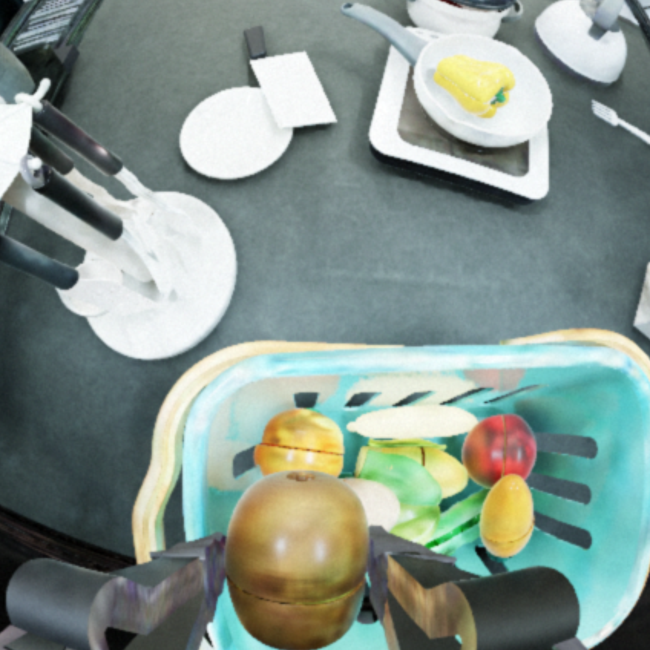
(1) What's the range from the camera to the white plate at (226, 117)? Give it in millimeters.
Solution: It's about 307 millimeters away.
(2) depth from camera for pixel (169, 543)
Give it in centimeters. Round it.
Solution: Depth: 26 centimeters.
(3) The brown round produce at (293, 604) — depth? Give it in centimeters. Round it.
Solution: Estimated at 9 centimeters.
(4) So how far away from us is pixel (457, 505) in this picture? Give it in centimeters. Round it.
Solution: I'd estimate 25 centimeters.
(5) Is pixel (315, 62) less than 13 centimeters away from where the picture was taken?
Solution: no
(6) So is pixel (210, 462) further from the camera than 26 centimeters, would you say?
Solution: no
